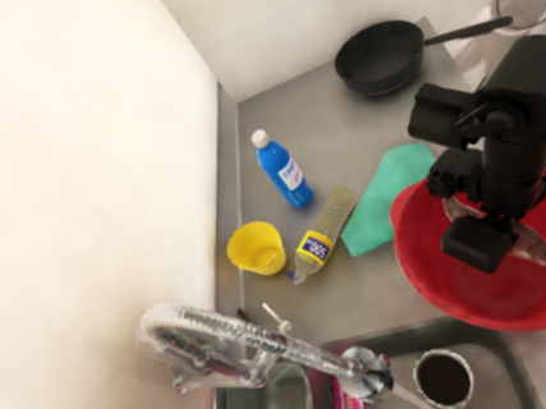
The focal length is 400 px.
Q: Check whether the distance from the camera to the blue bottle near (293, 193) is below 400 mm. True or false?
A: False.
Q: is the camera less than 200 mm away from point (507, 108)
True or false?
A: False.
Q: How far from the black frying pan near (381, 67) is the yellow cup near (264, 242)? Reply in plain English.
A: The Euclidean distance from the yellow cup near (264, 242) to the black frying pan near (381, 67) measures 548 mm.
